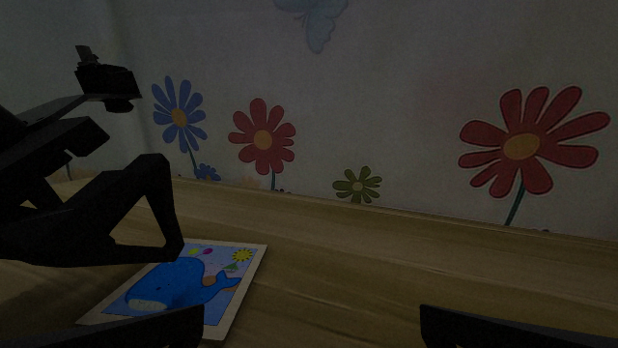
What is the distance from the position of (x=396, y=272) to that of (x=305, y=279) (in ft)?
0.322

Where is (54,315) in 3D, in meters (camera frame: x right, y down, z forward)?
(-0.194, 0.108, 0.150)

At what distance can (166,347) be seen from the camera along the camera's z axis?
133 millimetres

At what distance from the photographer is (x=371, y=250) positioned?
0.802 ft

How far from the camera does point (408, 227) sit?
0.305 meters

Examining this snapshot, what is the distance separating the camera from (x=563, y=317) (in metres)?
0.167

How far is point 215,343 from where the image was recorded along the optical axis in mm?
134

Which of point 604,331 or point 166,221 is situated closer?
point 166,221

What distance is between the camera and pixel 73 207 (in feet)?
0.292

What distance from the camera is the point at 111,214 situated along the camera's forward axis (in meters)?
0.094

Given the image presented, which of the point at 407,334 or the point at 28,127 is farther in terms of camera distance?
the point at 407,334

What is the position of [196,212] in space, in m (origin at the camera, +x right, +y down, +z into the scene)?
(-0.186, 0.063, 0.325)

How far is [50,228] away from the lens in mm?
76

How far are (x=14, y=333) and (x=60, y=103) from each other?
163 millimetres

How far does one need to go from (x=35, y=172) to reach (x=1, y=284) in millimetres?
153

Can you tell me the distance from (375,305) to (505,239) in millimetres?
255
